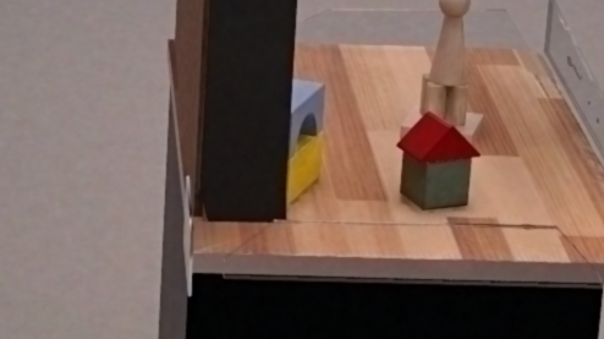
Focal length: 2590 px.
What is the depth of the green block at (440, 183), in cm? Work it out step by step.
Actual size ≈ 4.0 cm
Edge pixels: (401, 180), (469, 186)
Apparent size = √((469 − 401)² + (186 − 180)²) = 68 px
Distance from the camera = focal length × actual size ÷ apparent size = 2590 × 4.0 ÷ 68 = 152.4 cm
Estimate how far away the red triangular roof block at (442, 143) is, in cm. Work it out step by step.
Actual size ≈ 2.3 cm
Edge pixels: (430, 161), (454, 127)
Apparent size = √((454 − 430)² + (161 − 127)²) = 42 px
Distance from the camera = focal length × actual size ÷ apparent size = 2590 × 2.3 ÷ 42 = 141.8 cm
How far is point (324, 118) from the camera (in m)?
1.62
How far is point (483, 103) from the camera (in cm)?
166.6
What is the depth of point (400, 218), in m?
1.46
